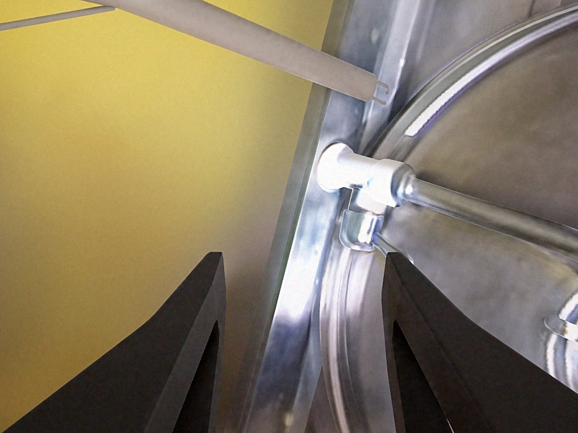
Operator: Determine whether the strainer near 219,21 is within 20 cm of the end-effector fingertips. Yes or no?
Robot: No
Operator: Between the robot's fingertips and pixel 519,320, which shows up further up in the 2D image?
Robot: The robot's fingertips are further up in the 2D image.
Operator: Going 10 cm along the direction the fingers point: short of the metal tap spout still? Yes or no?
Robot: Yes
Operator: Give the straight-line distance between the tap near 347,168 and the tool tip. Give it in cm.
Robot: I estimate 34.2 cm.
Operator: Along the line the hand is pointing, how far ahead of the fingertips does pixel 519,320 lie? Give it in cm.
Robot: That'd be 18.1 cm.
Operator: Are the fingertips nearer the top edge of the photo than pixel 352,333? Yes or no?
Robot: Yes.
